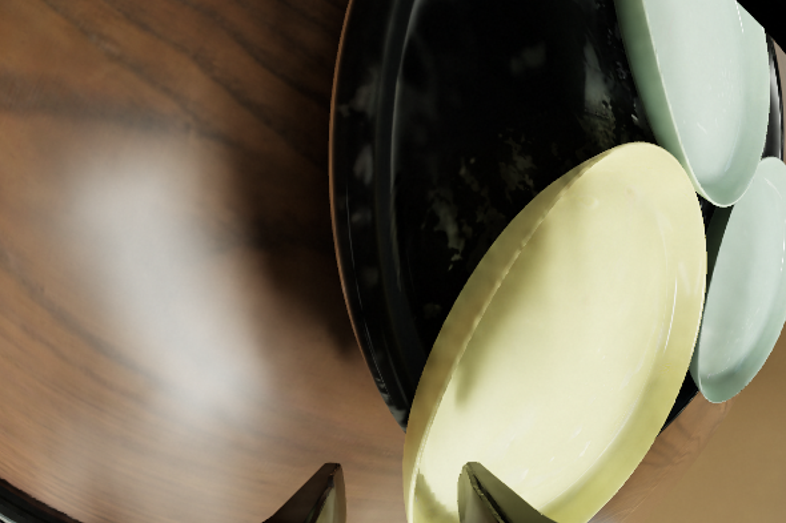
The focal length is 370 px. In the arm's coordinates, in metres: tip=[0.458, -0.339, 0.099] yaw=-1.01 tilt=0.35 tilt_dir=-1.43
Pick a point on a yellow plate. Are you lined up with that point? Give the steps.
Yellow plate: at (581, 393)
Going straight down, the gripper lands at: (361, 390)
Offset right in the picture ≈ 0.089 m
Offset up in the picture ≈ -0.017 m
Picture right, in the arm's axes = (cos(yaw), sin(yaw)) = (cos(-1.01), sin(-1.01)) = (0.532, -0.847)
Picture up, in the arm's axes = (-sin(yaw), cos(yaw)) = (0.847, 0.532)
Move = offset right × picture right + offset up × picture up = 0.089 × (0.532, -0.847) + (-0.017) × (0.847, 0.532) = (0.033, -0.084) m
Target = tip + move = (0.458, -0.339) + (0.033, -0.084) = (0.491, -0.423) m
Length of the move = √(0.033² + (-0.084)²) = 0.090 m
Lined up (within 0.02 m)? 0.090 ≥ 0.02, so no
